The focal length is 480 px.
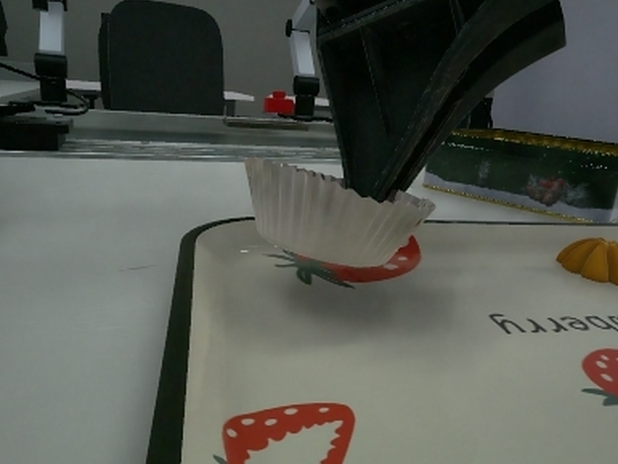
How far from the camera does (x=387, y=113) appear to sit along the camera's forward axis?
0.711ft

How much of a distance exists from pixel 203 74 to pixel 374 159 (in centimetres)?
198.8

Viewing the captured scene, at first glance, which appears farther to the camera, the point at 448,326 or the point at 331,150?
the point at 331,150

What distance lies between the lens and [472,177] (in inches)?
17.37

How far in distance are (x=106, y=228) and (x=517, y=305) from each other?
226 millimetres

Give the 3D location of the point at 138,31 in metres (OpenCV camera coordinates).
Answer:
(-0.674, -0.795, 1.901)

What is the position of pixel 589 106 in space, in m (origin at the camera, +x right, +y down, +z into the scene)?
(0.485, -0.216, 0.819)

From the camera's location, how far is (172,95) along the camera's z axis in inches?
78.51

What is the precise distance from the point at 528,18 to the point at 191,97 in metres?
1.97

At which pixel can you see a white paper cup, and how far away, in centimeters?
[339, 219], 16.0 centimeters

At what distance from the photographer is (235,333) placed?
0.17 metres

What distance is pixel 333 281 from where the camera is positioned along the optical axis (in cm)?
22.1

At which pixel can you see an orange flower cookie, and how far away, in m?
[601,264], 0.246 m

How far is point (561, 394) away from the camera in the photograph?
0.488 feet

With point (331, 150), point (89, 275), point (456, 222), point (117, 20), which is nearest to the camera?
point (89, 275)

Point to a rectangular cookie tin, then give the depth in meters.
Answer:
[541, 172], 0.399 meters

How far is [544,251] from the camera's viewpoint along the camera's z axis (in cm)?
28.8

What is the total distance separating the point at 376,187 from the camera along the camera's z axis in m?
0.21

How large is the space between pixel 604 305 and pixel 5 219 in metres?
0.33
